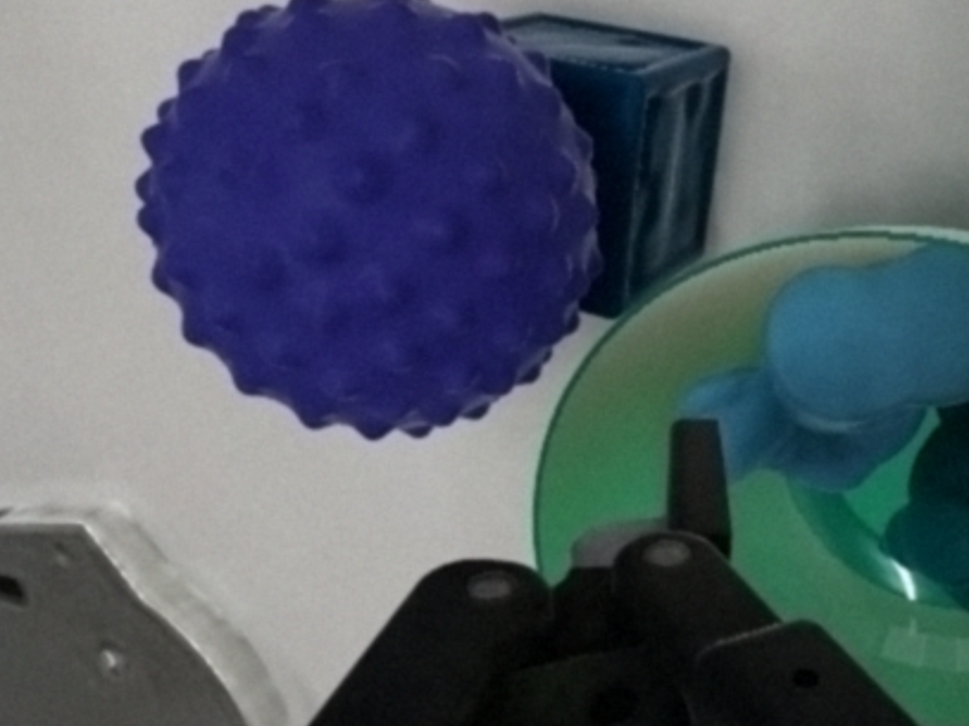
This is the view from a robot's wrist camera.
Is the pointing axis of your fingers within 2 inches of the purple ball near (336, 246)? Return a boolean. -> False
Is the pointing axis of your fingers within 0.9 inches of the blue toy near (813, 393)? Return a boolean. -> True
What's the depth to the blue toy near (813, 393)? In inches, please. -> About 8 inches from the camera.
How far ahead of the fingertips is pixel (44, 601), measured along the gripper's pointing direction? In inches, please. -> I'd say 9 inches.
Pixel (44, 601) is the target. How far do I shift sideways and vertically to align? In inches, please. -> 11 inches left and 7 inches down to line up with pixel (44, 601).
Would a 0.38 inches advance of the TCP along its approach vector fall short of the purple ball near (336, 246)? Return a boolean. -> True
